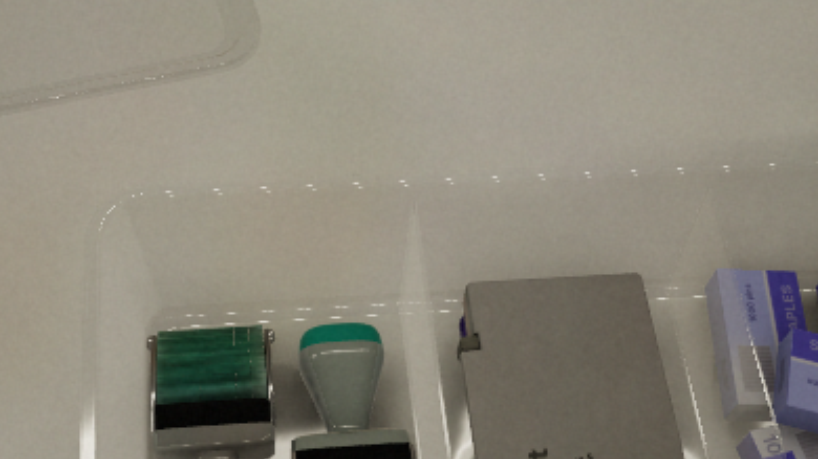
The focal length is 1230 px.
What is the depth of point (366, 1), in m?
0.491
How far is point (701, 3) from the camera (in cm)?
50.4
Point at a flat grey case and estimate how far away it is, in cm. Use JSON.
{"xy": [605, 443], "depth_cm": 37.1}
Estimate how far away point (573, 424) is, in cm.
37.4
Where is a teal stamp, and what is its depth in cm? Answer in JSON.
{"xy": [225, 432], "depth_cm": 36.8}
